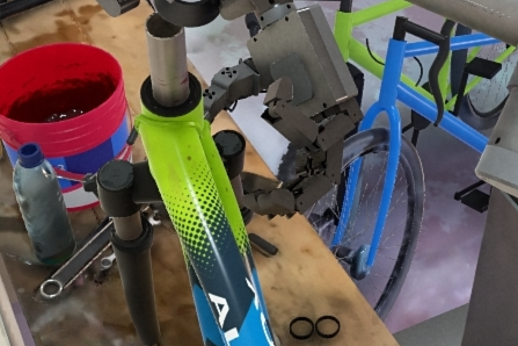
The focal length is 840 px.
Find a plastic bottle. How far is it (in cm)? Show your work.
Position in the image: (46, 238)
Opposite edges: (22, 213), (64, 201)
Size in the image = sqrt((64 - 22)^2 + (213 - 201)^2) = 44 px
Real size ≈ 5.9 cm
Depth = focal length * real size / size in the image = 840 * 5.9 / 44 = 112.6 cm
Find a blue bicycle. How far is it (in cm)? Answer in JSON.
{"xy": [400, 146], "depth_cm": 211.0}
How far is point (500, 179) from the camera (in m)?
0.425
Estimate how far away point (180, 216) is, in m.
0.646
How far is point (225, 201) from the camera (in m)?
0.691
